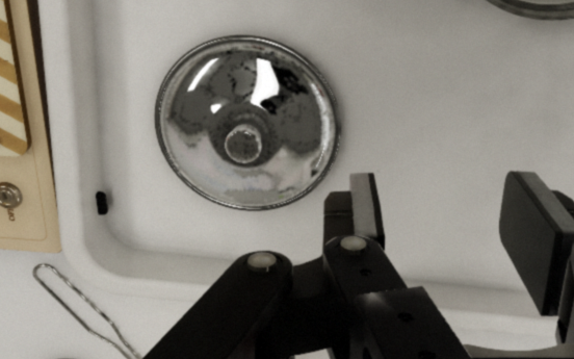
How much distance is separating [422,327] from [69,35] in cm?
23.0

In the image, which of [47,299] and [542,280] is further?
[47,299]

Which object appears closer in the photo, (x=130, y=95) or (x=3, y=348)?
(x=130, y=95)

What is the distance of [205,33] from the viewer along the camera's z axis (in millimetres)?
292

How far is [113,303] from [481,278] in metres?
0.218

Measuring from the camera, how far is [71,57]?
276 millimetres

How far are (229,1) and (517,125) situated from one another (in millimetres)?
151

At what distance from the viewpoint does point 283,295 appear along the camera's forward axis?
0.378 ft

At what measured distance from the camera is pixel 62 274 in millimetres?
366

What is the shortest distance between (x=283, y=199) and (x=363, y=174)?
0.161m

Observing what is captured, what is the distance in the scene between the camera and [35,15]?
27.7 cm

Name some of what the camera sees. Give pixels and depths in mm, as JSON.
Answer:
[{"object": "silver lid", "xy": [276, 103], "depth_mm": 292}]

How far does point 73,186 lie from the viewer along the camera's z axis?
0.990 ft

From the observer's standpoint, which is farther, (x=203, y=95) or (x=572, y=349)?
(x=203, y=95)

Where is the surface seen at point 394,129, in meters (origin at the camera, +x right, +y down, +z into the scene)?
(0.054, -0.025, 0.305)

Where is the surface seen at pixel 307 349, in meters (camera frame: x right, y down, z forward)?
(0.004, 0.034, 0.122)

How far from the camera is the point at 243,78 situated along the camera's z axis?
11.37 inches

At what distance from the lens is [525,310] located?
32.5cm
